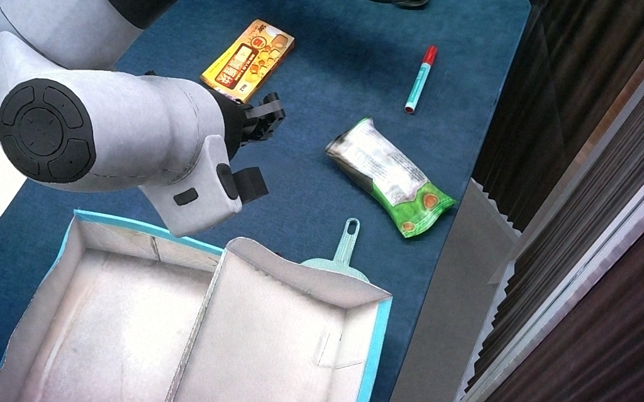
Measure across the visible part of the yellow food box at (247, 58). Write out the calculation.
Physical size ~ 7.8 cm
Opposite edges: (232, 45), (268, 76)
Size in pixels = sqrt((268 - 232)**2 + (76 - 45)**2) = 48 px
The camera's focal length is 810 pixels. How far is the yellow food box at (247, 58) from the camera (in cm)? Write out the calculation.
Distance from the camera = focal length * physical size / size in pixels = 810 * 7.8 / 48 = 131.6 cm
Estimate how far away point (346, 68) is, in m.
1.312
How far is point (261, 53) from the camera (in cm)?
129.0
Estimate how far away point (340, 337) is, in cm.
106.5
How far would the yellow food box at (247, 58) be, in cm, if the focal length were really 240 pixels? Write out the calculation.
Distance from the camera = focal length * physical size / size in pixels = 240 * 7.8 / 48 = 39.0 cm
